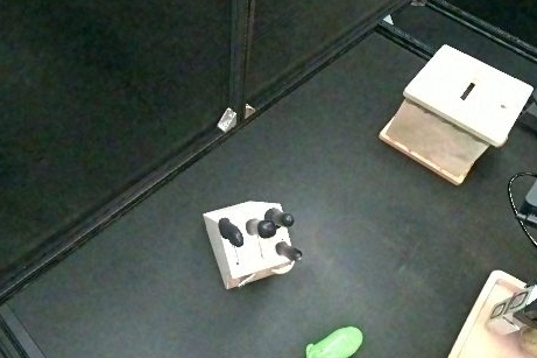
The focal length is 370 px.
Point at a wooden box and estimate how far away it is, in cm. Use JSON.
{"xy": [477, 107], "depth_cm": 52.7}
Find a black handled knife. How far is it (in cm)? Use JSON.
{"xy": [232, 230], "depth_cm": 33.4}
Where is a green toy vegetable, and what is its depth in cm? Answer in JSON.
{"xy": [325, 348], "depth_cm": 42.2}
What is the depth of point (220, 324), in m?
0.46
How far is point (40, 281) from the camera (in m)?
0.47
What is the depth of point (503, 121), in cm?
51.5
